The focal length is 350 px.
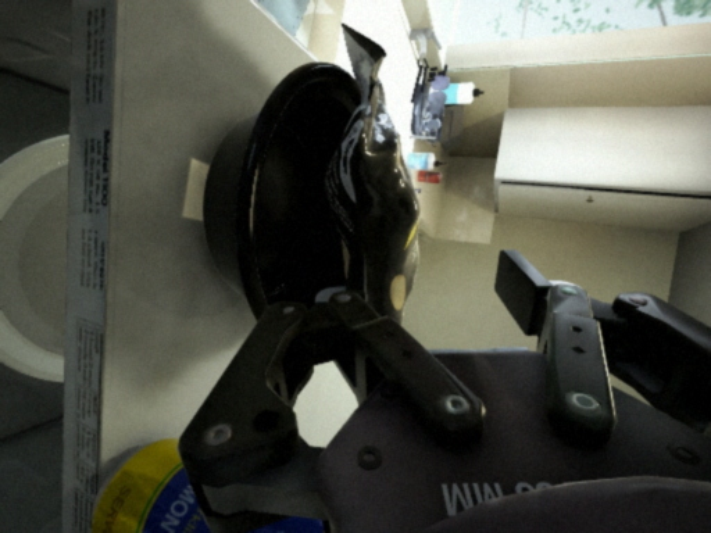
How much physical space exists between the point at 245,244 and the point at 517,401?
0.12 meters

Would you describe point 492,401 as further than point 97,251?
No

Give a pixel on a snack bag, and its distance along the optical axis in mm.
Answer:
[389, 220], 163 mm

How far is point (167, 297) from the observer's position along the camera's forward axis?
7.44 inches

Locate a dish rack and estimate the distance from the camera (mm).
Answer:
(431, 121), 1473 mm

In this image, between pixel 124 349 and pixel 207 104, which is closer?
pixel 124 349

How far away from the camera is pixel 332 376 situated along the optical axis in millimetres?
406

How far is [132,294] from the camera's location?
17.1cm

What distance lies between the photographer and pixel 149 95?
0.16 m

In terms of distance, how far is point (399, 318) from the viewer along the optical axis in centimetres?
21.6

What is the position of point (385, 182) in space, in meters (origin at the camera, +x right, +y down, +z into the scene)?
(0.012, -0.035, 0.145)

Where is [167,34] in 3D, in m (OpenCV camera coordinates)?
(-0.090, -0.111, 0.167)

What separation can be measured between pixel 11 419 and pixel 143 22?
15.87 inches

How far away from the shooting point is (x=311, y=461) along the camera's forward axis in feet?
0.25

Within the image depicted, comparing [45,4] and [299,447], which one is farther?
[45,4]

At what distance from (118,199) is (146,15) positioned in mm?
83

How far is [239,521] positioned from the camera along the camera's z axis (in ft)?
0.25

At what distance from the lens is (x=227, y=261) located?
0.20 meters

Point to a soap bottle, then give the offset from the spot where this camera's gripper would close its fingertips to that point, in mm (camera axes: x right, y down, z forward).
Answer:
(427,161), offset (271, -449, 1331)

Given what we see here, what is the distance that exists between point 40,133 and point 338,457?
42.6 cm
